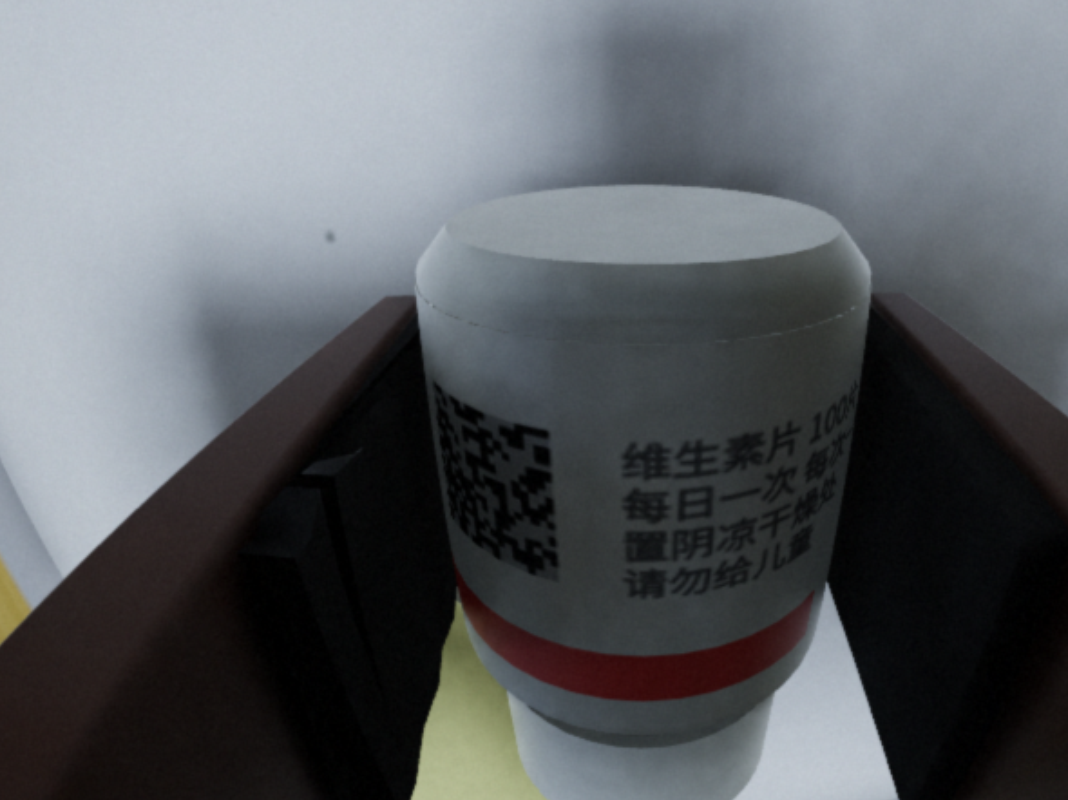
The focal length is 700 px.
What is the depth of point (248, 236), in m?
0.087
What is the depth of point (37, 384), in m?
0.095
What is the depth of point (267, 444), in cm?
3.6
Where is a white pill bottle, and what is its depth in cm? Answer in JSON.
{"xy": [672, 337], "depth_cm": 3.9}
